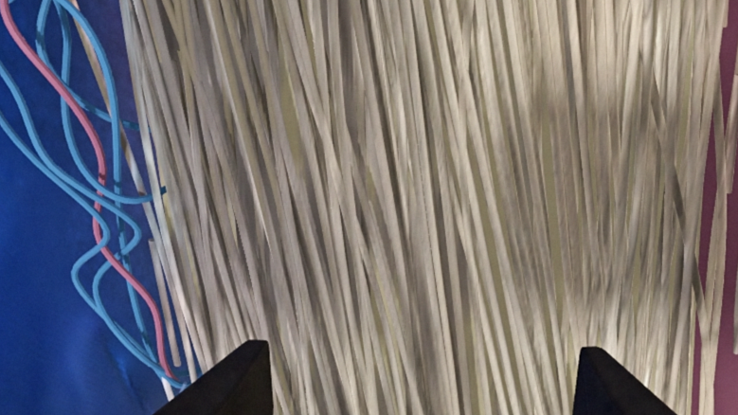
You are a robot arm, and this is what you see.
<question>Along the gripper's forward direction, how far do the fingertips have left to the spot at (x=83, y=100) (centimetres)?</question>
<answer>11.7</answer>
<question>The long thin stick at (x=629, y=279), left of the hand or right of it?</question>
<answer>right</answer>
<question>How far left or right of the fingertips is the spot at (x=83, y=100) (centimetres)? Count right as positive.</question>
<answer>-9.6</answer>
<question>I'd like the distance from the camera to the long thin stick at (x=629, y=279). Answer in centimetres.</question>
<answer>24.4</answer>
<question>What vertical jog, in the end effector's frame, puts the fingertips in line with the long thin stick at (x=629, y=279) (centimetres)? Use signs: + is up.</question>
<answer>-6.5</answer>
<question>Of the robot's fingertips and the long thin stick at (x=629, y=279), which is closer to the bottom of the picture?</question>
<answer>the robot's fingertips</answer>
